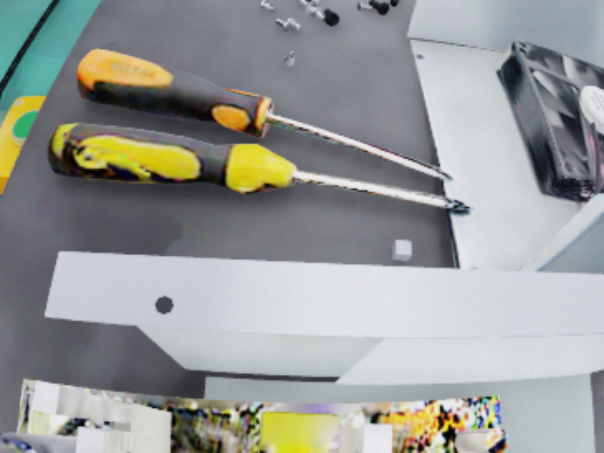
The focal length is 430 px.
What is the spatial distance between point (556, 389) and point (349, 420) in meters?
0.084

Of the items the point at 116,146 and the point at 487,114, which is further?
the point at 487,114

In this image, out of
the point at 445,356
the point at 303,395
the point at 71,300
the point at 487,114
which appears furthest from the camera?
the point at 487,114

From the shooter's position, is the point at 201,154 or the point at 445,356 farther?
the point at 201,154

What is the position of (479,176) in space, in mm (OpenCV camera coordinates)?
(70, -20, 161)

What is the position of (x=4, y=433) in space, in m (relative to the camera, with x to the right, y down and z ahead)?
(-0.057, 0.040, 0.063)

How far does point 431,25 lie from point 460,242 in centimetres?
12.1

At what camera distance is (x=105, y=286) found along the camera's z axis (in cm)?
4.7

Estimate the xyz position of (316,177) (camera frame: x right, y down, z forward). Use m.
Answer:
(0.005, -0.017, 0.150)

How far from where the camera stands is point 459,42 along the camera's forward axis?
20.7cm

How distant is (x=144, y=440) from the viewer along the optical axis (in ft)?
0.250

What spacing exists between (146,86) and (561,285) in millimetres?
157

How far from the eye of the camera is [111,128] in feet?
0.479

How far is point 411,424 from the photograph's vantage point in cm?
10.5

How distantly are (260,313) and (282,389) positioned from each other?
0.089 m

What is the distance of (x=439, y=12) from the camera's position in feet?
0.630

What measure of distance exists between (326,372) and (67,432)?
0.252ft

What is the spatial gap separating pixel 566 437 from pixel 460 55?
182 mm

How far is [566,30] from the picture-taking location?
7.50 inches

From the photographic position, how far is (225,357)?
10.6cm

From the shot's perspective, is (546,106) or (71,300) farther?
(546,106)

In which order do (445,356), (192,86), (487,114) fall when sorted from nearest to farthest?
(445,356) → (192,86) → (487,114)

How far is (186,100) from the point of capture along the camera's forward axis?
0.523 ft
